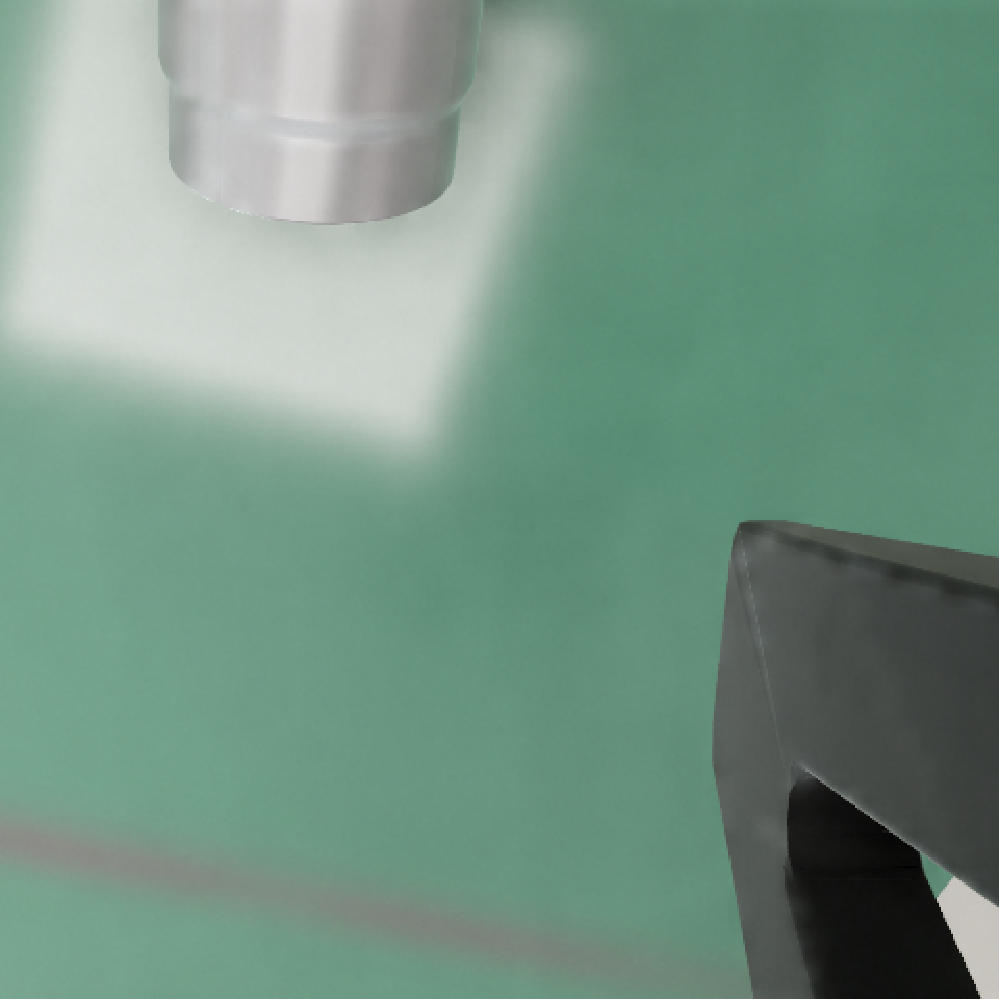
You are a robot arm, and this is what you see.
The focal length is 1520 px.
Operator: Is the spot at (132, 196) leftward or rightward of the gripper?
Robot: To grasp the spot at (132, 196), the jaws have to slide left.
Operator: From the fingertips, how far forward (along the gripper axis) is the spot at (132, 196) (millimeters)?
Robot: Along where the gripper points, the separation between its tips and the spot at (132, 196) is 76 mm.
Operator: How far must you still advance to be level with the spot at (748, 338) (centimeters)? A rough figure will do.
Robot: Along the gripper's pointing direction, the spot at (748, 338) lies ahead of the fingertips by 8 cm.
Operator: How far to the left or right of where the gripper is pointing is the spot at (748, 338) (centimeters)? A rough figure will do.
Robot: The left-right offset of the spot at (748, 338) with respect to the end effector is 4 cm to the right.
